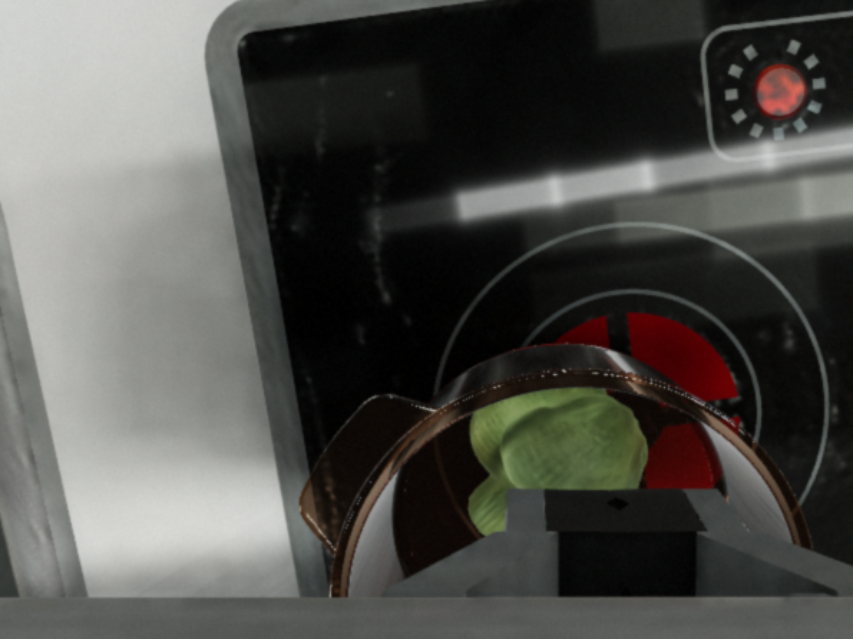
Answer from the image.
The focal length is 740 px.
How much distance separates the camera from the spot at pixel (698, 47)?
A) 0.088 metres
B) 0.159 metres
Answer: B) 0.159 metres
Work out how far left or right the spot at pixel (698, 47) is from the claw.
A) left by 0.025 metres
B) right by 0.025 metres
Answer: B) right by 0.025 metres
What is the up/down distance the TCP must travel in the tool frame to align with the spot at pixel (698, 47)?
A) up by 0.082 metres
B) down by 0.082 metres
Answer: A) up by 0.082 metres
